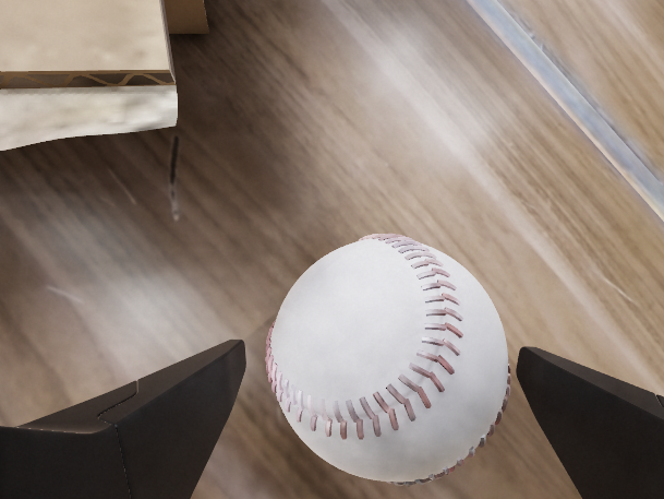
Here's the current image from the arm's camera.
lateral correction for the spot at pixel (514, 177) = right 7.5 centimeters
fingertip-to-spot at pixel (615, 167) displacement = right 14.1 centimeters, then up 6.1 centimeters, then forward 11.1 centimeters
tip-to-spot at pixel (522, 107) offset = right 8.5 centimeters, then up 9.3 centimeters, then forward 11.3 centimeters
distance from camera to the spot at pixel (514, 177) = 17.9 centimeters
